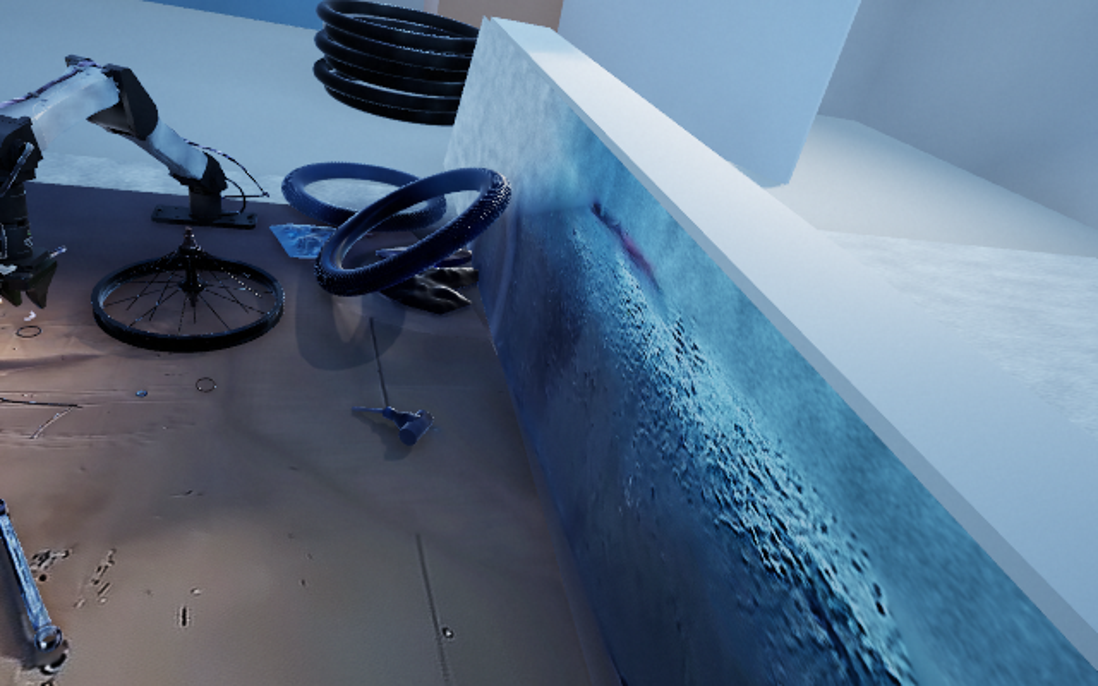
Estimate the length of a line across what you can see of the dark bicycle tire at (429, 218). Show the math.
Actual size ≈ 41.2 cm
Edges: (317, 280), (506, 177)
Apparent size = √((506 − 317)² + (280 − 177)²) = 215 px
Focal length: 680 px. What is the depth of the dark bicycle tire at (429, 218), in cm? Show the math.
Distance from the camera = focal length × actual size ÷ apparent size = 680 × 41.2 ÷ 215 = 130.3 cm
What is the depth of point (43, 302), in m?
1.068
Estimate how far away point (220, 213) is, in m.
1.474
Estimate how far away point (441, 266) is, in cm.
152.1
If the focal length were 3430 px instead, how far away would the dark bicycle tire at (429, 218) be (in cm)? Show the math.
Distance from the camera = focal length × actual size ÷ apparent size = 3430 × 41.2 ÷ 215 = 657.3 cm
